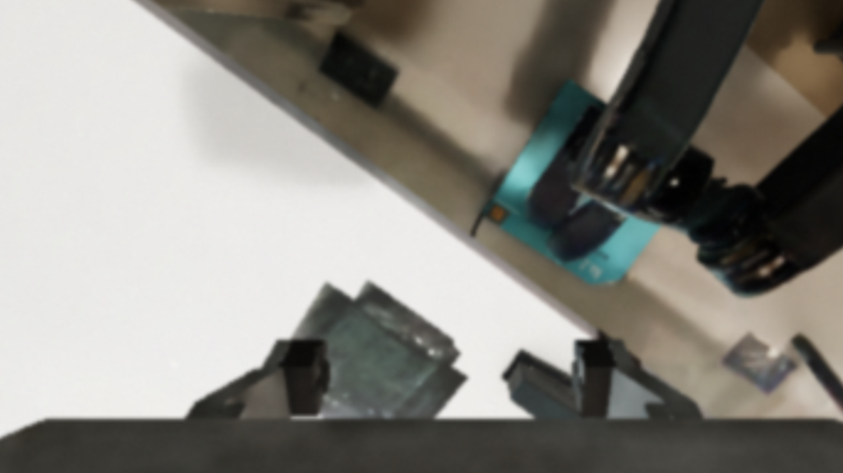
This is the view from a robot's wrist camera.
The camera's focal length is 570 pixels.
### I need to center on the point at (526, 289). Shift left or right?
A: right
B: left
A

### What's the depth of the point at (126, 107) in this frame?
A: 99.1 cm
B: 45.7 cm
B

### How far is the point at (449, 358) from where the picture was taken?
A: 49.5 cm
B: 34.5 cm
A

### How far is the point at (126, 107) laterally from where the fingertips are?
A: 27.2 cm left
B: 27.2 cm right
A

### right of the claw: the point at (449, 358)?
A: No
B: Yes
A

### From the camera, how far is the point at (526, 289)?
A: 29.3 cm
B: 46.6 cm
C: 18.4 cm
D: 11.5 cm
B

